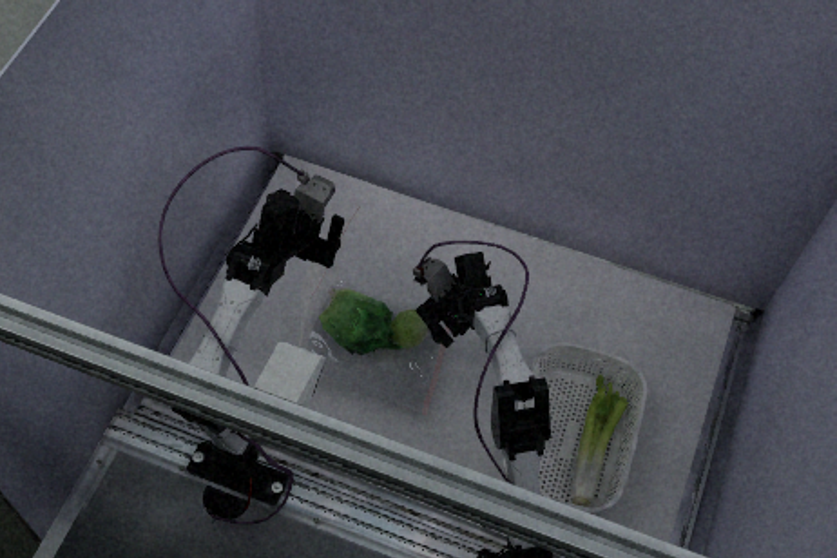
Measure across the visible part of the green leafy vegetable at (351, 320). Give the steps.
True size ≈ 15.6 cm
Edge pixels: (324, 310), (391, 337)
Size in the image = √((391 - 324)² + (337 - 310)²) = 72 px
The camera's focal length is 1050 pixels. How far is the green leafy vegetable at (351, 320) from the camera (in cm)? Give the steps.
Distance from the camera = focal length · true size / size in the image = 1050 · 15.6 / 72 = 227.5 cm
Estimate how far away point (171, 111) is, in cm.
195.0
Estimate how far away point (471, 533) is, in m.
2.090
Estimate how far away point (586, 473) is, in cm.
208.7
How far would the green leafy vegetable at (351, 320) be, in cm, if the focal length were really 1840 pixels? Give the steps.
Distance from the camera = focal length · true size / size in the image = 1840 · 15.6 / 72 = 398.7 cm
